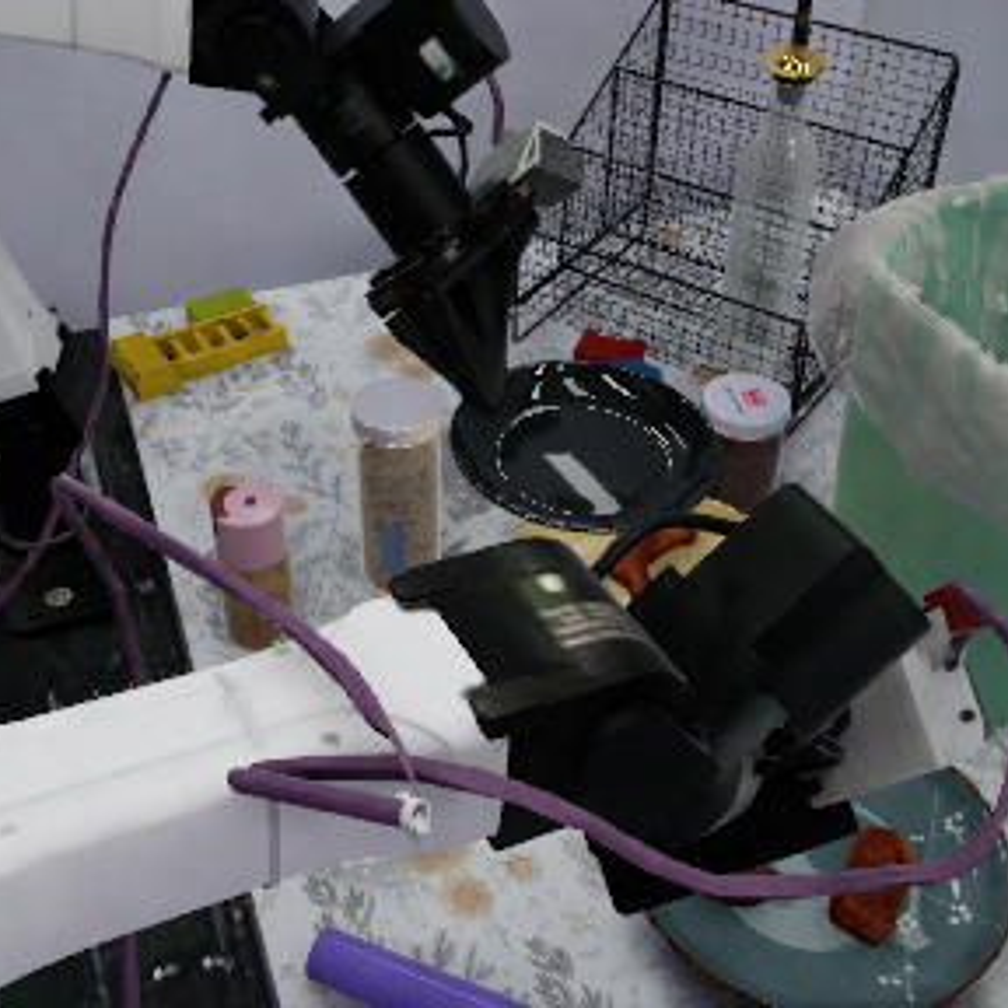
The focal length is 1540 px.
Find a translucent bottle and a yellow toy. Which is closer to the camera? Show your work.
Translucent bottle: at (785, 218), depth: about 107.5 cm
Yellow toy: at (134, 355), depth: about 123.9 cm
Comparison: 107.5 < 123.9
Closer: translucent bottle
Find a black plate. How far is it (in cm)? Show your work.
Position in the image: (621, 442)
Edge pixels: (452, 448), (720, 448)
Size in the image = 720 - 452 = 268 px
Real size: about 15.1 cm
Distance = focal length * real size / size in the image = 1540 * 15.1 / 268 = 86.8 cm
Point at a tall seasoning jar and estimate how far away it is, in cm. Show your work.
Position in the image: (386, 481)
Edge pixels: (360, 516), (440, 513)
Size in the image = sqrt((440 - 360)^2 + (516 - 513)^2) = 80 px
Real size: about 5.3 cm
Distance = focal length * real size / size in the image = 1540 * 5.3 / 80 = 102.0 cm
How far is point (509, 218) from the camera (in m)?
0.89
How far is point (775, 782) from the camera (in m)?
0.58
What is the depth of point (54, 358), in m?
1.00
